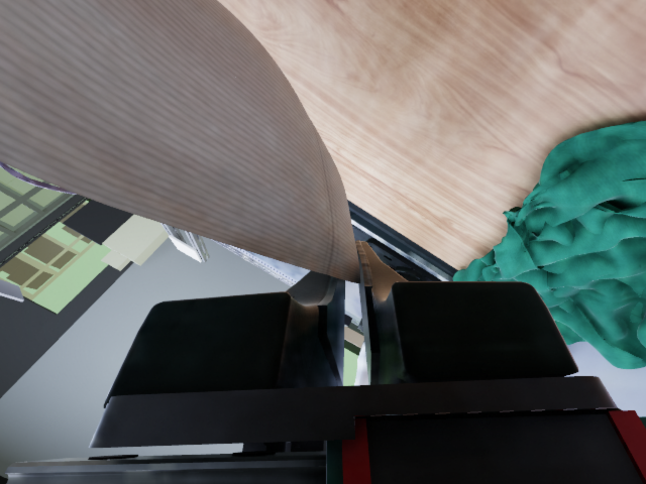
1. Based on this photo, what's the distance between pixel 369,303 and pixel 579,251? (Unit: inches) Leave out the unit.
10.3
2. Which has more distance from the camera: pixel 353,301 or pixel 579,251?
pixel 353,301
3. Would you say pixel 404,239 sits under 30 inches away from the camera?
yes
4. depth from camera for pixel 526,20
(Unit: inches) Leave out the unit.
5.4
